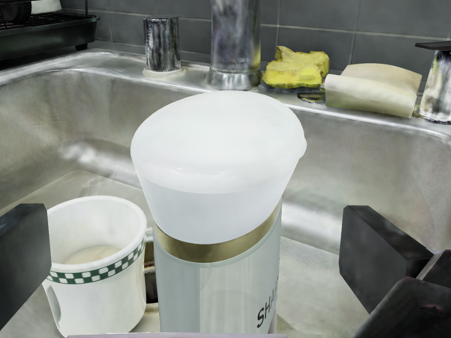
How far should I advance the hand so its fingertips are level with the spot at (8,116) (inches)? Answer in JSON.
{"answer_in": 13.8}
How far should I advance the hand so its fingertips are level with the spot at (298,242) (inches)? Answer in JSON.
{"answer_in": 9.7}
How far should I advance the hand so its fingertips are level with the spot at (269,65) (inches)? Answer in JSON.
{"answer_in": 12.4}
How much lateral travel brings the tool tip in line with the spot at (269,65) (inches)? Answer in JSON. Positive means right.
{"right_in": 2.7}
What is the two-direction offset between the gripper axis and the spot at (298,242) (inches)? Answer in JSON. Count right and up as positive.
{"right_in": 3.7, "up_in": -4.4}
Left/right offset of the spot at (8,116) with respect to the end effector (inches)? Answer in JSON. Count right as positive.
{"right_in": -9.2}
